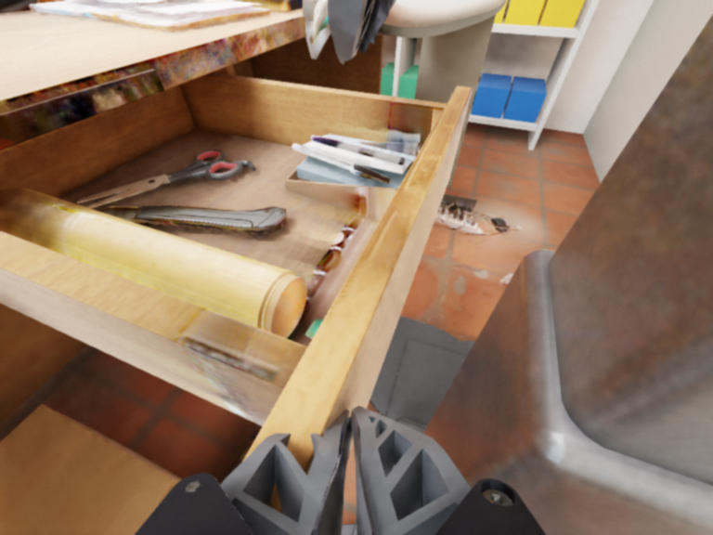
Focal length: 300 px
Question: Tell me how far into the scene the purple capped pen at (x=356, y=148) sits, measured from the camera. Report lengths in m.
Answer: 0.318

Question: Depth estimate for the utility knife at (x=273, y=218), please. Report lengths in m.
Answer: 0.262

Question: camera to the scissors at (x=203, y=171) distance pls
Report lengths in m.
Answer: 0.332

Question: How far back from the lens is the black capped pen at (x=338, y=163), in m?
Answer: 0.313

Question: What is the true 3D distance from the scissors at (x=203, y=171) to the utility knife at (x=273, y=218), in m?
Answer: 0.134

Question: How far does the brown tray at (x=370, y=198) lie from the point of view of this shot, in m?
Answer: 0.273

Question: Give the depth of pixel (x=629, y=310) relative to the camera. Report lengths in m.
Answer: 0.089

